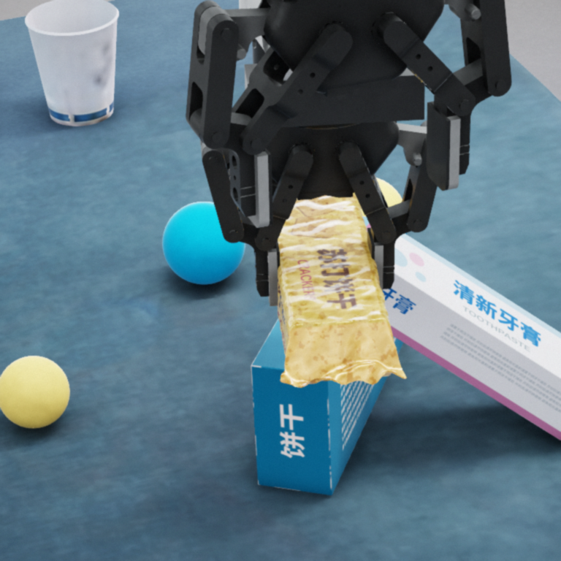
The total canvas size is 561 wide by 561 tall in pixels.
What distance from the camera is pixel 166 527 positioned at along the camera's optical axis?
1245 millimetres

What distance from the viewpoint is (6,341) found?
1.44 m

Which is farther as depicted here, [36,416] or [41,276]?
[41,276]

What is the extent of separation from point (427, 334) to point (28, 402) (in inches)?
10.53

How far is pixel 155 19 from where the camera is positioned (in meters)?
1.95

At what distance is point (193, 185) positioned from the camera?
5.384ft

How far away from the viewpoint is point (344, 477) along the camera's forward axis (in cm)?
128.3

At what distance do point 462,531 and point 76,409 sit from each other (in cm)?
29.2

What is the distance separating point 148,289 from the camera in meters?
1.50

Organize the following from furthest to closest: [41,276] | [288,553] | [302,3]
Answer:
[41,276] → [288,553] → [302,3]

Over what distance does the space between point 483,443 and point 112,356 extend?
28.1cm

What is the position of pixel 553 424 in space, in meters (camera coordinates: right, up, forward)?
(0.177, -0.093, 1.296)

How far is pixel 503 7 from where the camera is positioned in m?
0.89

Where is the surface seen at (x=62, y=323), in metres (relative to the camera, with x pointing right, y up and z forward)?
(-0.159, -0.031, 1.462)

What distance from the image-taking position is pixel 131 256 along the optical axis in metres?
1.54

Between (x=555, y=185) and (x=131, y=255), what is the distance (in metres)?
0.35

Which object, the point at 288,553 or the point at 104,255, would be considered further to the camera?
the point at 104,255
